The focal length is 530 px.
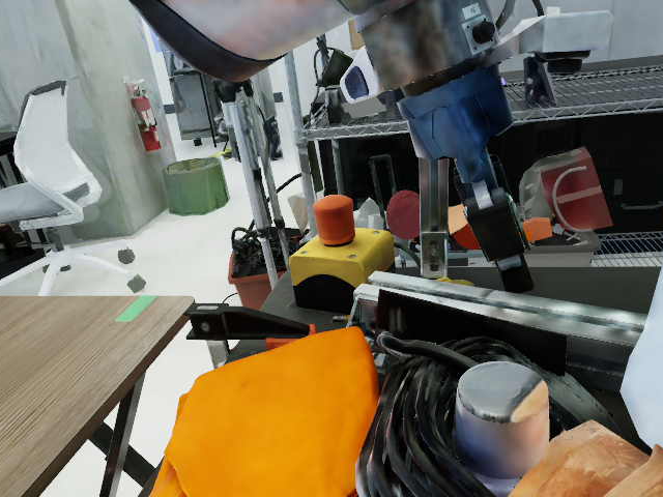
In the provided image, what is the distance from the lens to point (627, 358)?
315 mm

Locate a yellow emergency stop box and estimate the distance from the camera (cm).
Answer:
[327, 285], 47.8 cm

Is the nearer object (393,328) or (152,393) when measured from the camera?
(393,328)

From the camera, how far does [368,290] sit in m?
0.412

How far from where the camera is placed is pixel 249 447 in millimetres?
302

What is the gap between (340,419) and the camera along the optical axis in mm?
308

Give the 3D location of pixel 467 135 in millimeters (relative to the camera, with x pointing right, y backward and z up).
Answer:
(92, -354, 77)

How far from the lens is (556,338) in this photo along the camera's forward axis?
0.303 m

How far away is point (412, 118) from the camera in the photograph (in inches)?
14.68

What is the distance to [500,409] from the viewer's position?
0.761 ft

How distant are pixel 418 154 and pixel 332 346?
0.158 metres

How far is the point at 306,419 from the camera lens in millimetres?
307

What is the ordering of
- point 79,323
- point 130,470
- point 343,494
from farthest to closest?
point 130,470
point 79,323
point 343,494

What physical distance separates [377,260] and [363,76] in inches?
6.46

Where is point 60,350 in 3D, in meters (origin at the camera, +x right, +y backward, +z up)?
(-0.294, -0.576, -0.111)

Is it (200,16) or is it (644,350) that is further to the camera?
(200,16)

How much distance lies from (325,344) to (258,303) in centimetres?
153.4

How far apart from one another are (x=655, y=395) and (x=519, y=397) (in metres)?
0.054

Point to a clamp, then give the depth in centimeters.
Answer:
[232,321], 43.1 centimeters
